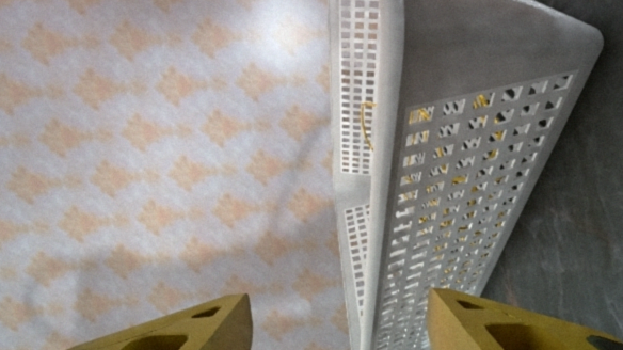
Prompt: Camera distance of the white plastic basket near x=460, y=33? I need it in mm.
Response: 103 millimetres

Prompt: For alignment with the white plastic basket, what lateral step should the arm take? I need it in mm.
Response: right 38 millimetres

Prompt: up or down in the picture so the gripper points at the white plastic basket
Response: up

